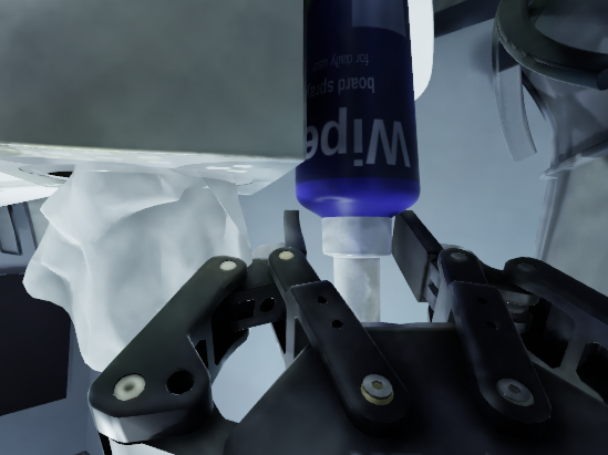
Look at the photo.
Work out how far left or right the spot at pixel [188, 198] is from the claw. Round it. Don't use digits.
Left: seven centimetres
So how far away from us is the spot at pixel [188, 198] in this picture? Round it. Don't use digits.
Eighteen centimetres
